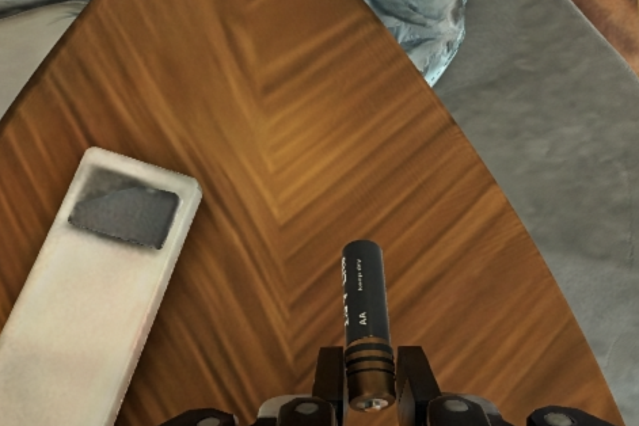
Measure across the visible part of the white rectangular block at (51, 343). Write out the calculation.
Real size ≈ 4.6 cm
Edges: (7, 322), (129, 381)
Apparent size = sqrt((129 - 7)^2 + (381 - 322)^2) = 136 px
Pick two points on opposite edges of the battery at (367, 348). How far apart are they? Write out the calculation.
Real size ≈ 5.3 cm
Edges: (356, 240), (375, 412)
Apparent size = sqrt((375 - 356)^2 + (412 - 240)^2) = 173 px
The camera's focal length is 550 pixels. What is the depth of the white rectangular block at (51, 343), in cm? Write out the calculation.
Distance = focal length * real size / apparent size = 550 * 4.6 / 136 = 18.6 cm
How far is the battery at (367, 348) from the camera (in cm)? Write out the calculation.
Distance = focal length * real size / apparent size = 550 * 5.3 / 173 = 16.8 cm
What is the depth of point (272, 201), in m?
0.242
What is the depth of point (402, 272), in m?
0.248
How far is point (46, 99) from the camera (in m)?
0.231
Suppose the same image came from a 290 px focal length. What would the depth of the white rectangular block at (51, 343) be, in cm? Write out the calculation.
Distance = focal length * real size / apparent size = 290 * 4.6 / 136 = 9.8 cm
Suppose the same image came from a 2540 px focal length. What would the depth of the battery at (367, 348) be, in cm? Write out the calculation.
Distance = focal length * real size / apparent size = 2540 * 5.3 / 173 = 77.8 cm
